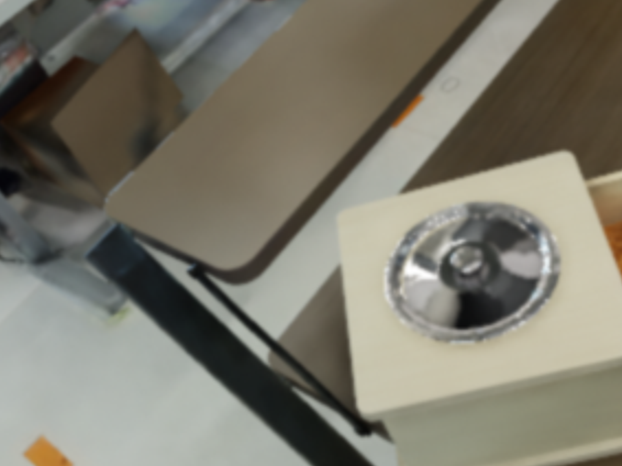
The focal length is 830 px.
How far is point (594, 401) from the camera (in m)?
0.451
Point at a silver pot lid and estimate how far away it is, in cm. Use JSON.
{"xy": [442, 278], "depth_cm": 46.2}
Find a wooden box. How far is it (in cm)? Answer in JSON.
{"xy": [587, 390], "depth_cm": 44.2}
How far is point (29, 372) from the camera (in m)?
1.677
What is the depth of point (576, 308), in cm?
43.0
